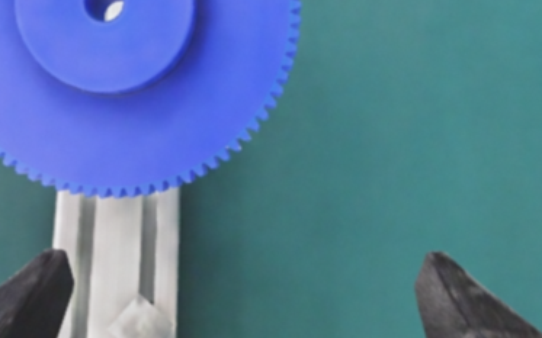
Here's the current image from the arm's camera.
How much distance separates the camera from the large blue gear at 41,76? 0.211 metres
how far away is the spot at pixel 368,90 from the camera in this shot 0.409 metres
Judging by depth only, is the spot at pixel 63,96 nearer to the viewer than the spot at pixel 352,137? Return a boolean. true
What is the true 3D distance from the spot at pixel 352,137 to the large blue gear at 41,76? 0.225 metres
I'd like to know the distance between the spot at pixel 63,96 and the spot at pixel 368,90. 0.237 metres
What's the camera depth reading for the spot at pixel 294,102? 0.395 metres
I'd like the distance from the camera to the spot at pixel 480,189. 0.411 metres
